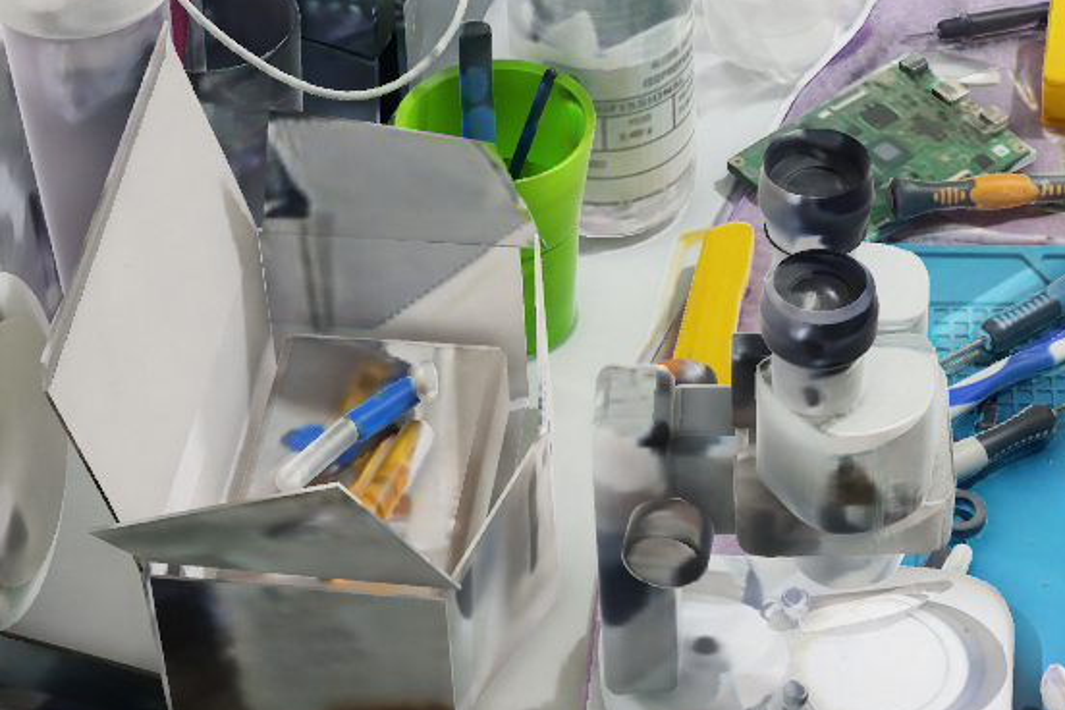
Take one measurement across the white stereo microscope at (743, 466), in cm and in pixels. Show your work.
True size ≈ 11.7 cm
Edge pixels: (592, 472), (952, 459)
Apparent size = √((952 - 592)² + (472 - 459)²) = 360 px
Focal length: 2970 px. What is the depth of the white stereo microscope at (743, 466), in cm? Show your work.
Depth = focal length × true size / apparent size = 2970 × 11.7 / 360 = 96.5 cm
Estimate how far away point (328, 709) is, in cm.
103.8
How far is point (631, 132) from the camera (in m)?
1.217
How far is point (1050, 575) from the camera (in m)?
1.107
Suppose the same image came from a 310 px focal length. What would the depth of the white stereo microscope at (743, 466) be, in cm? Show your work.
Depth = focal length × true size / apparent size = 310 × 11.7 / 360 = 10.1 cm
